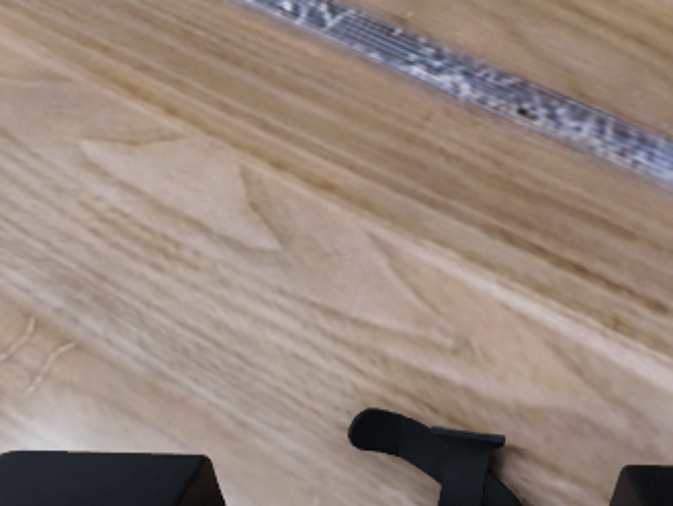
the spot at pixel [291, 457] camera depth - 0.178 meters.
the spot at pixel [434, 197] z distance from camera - 0.215 meters.
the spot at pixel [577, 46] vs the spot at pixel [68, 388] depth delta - 0.040 meters.
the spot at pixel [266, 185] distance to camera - 0.228 meters.
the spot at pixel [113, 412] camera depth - 0.194 meters.
